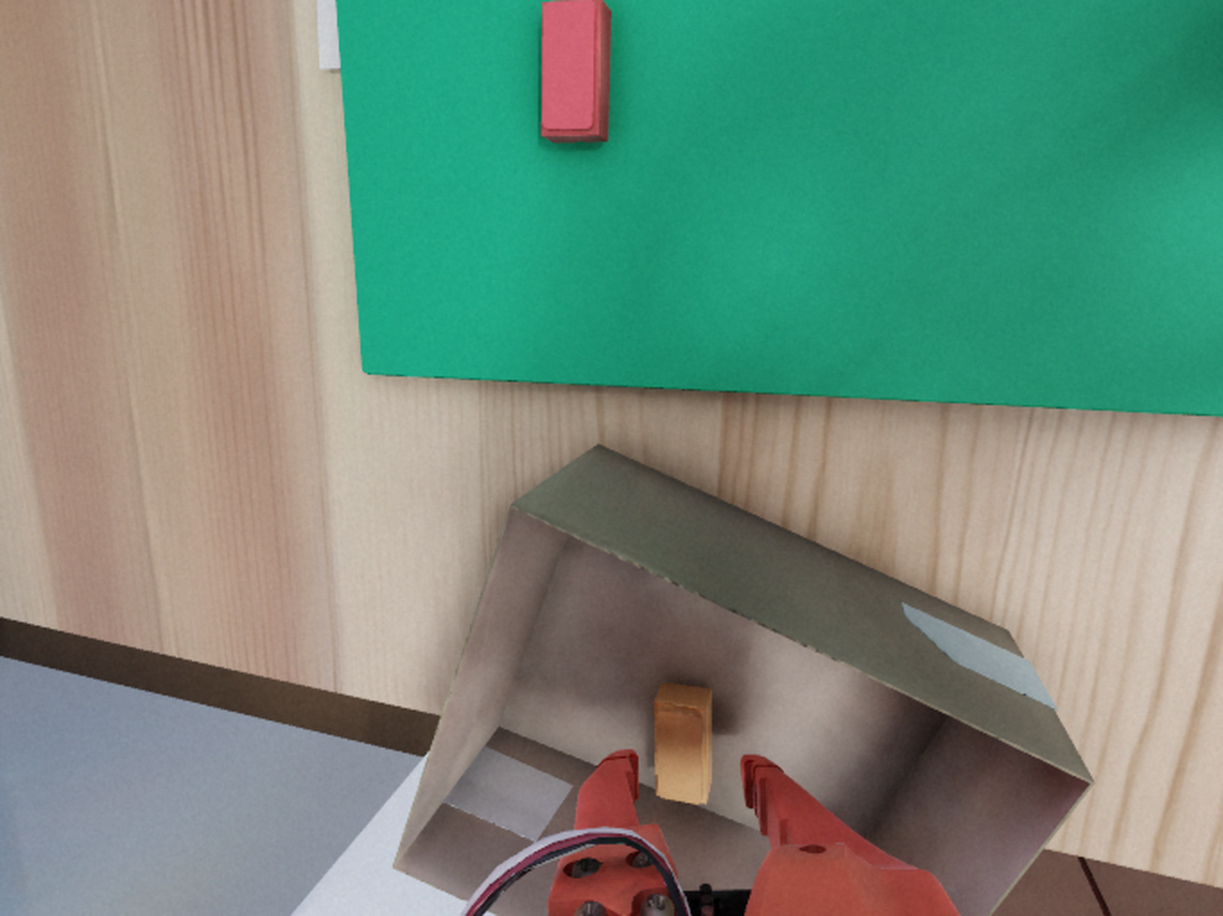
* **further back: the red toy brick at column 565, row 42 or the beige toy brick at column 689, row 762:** the beige toy brick
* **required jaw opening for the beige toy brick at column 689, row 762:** 0.017 metres
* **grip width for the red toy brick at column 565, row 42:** 0.017 metres
